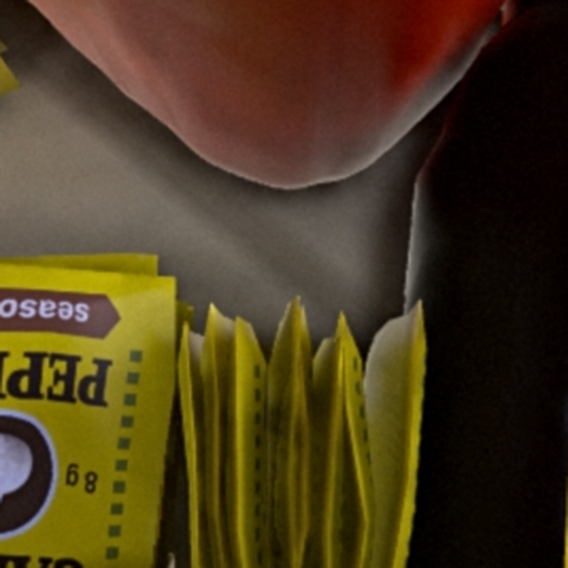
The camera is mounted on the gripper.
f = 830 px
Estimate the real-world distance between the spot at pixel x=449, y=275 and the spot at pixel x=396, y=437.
Somewhere around 1.3 inches.
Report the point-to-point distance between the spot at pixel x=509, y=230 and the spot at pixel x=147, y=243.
It comes to 3.5 inches.
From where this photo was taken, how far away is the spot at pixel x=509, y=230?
Roughly 5.7 inches from the viewpoint.
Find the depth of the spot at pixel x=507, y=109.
It's roughly 6.1 inches from the lens.
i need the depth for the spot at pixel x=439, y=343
I'd say 6.0 inches.
